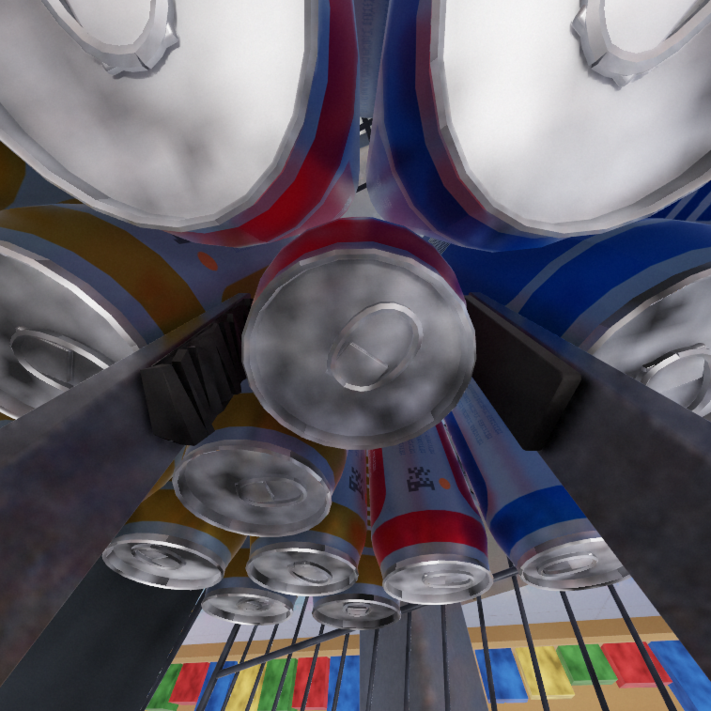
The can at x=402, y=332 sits 5.6 centimeters from the camera.
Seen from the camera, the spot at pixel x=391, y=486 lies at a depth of 14.1 centimeters.
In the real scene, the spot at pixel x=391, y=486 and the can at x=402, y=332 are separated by 11.8 centimeters, point to point.
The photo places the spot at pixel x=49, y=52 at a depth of 3.5 centimeters.
